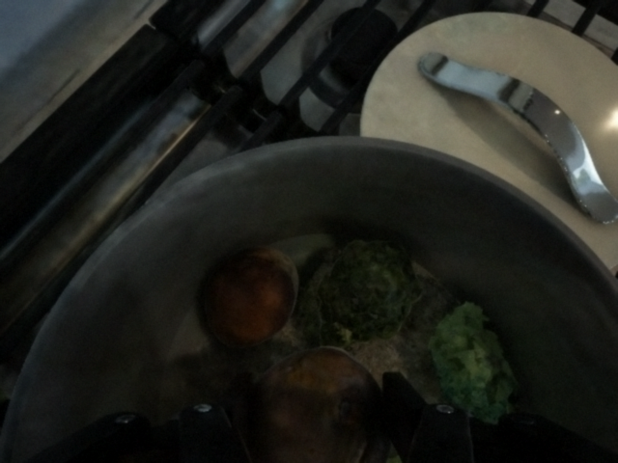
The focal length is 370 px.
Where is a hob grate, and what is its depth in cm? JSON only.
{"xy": [184, 25], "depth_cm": 27.3}
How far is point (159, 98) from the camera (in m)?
0.257
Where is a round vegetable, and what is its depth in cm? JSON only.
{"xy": [262, 300], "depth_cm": 17.8}
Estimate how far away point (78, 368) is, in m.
0.130
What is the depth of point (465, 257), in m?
0.184
